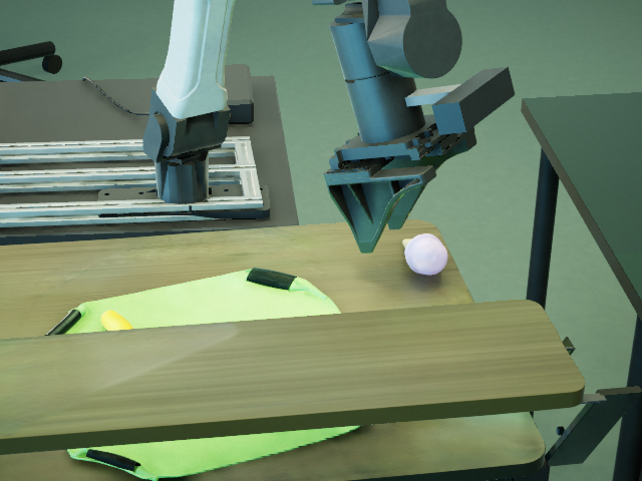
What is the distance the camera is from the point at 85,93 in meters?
1.835

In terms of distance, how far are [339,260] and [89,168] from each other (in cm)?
38.7

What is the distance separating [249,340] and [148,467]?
0.148 meters

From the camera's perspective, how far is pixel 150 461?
1.049 m

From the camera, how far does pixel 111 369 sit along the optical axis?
94.6 cm

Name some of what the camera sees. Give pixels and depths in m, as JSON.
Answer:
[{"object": "purple ice cream cone", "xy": [425, 247], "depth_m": 1.291}]

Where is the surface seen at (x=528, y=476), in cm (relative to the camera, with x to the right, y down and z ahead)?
(17.1, 19.5, 107.6)

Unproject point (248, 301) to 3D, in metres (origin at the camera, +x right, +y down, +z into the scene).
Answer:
(-0.071, 0.059, 1.269)

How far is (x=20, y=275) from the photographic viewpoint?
4.304 feet

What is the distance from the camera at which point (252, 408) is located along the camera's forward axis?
0.905m

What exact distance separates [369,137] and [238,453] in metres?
0.285

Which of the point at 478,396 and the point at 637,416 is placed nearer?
the point at 478,396

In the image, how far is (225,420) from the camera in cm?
89.3

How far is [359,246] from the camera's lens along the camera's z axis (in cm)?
115.4

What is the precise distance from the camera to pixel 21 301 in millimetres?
1268

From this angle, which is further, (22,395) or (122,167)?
(122,167)

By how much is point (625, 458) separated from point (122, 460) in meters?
0.769
